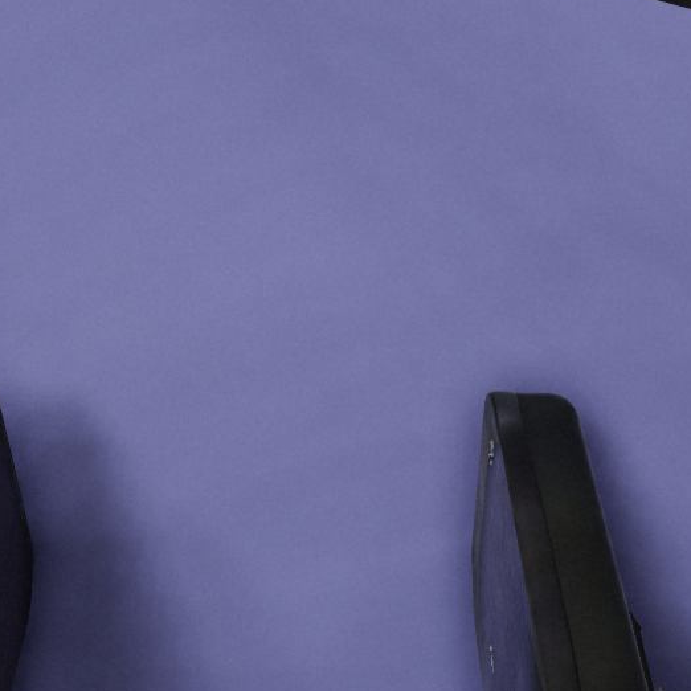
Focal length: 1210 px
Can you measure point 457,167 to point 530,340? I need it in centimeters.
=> About 1.7 cm.
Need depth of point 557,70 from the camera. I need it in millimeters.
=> About 110 mm.
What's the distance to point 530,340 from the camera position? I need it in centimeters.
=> About 10.4 cm.
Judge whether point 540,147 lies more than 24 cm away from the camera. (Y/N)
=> N.
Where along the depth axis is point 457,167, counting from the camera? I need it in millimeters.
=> About 108 mm.
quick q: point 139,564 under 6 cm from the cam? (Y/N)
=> N.
